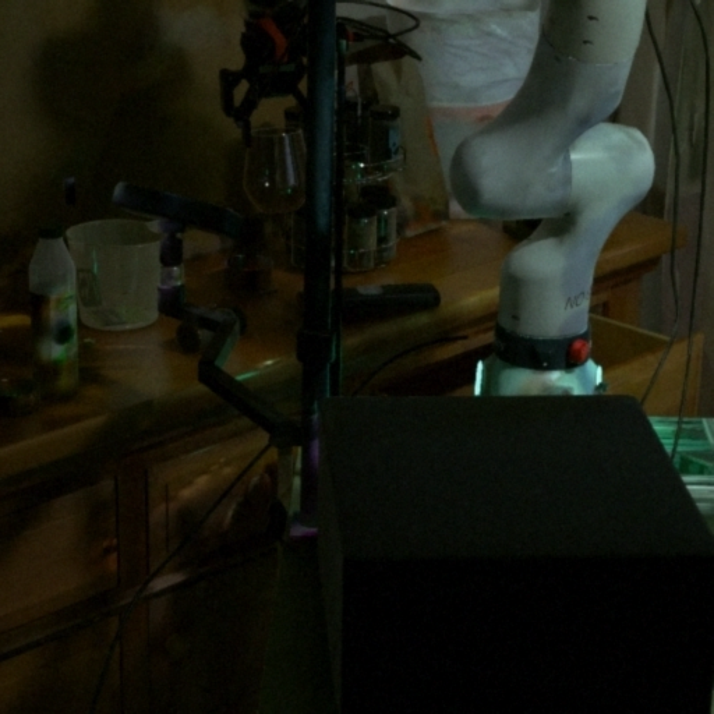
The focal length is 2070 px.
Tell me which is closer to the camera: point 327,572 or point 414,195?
point 327,572

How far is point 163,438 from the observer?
2.593 m

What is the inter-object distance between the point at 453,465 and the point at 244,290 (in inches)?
33.91

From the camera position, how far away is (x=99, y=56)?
285.4 centimetres

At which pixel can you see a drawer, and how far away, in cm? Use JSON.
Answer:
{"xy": [77, 550], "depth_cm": 255.0}

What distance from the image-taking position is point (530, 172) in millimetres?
2406

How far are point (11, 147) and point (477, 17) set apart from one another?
2.499ft

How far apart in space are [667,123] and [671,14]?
0.197 metres

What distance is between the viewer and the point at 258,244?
3125mm

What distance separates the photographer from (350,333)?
9.043 feet

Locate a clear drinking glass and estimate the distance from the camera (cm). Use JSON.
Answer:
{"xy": [271, 158], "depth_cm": 274.0}

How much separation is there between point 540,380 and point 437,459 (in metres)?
0.393

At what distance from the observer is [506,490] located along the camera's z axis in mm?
2066

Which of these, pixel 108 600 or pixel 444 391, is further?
pixel 444 391

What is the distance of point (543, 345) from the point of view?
98.23 inches

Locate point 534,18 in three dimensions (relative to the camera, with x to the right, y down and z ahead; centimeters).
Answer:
(27.2, -51.7, 317.2)

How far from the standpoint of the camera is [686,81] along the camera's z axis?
3.640 m

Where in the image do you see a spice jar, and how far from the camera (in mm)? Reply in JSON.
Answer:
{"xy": [363, 236], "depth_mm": 2952}

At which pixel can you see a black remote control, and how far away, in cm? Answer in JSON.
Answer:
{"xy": [405, 296], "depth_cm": 283.7}

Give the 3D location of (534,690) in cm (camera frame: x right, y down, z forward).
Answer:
(16.9, 31.7, 196.9)

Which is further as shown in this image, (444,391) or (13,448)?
(444,391)
